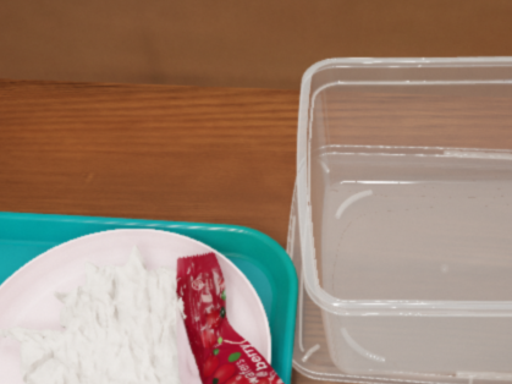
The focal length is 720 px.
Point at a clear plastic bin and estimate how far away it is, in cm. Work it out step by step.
Pixel: (458, 257)
Edge pixels: (503, 56), (503, 372)
Size in pixels = 372 - 56 = 316 px
True size ~ 19.8 cm
Distance = focal length * true size / size in pixels = 720 * 19.8 / 316 = 45.1 cm
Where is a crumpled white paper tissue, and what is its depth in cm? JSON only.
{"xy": [119, 355], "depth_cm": 42.7}
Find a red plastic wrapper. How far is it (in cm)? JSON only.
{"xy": [215, 351], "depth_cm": 43.8}
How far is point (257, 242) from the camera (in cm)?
48.8
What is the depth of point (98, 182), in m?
0.538
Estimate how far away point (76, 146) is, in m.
0.557
